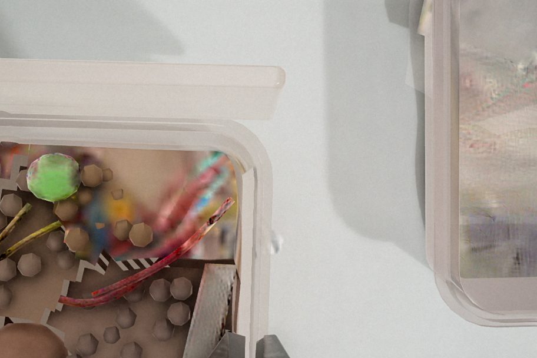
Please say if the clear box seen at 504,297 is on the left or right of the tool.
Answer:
My answer: right.
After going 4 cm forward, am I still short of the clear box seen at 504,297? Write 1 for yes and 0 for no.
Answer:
0
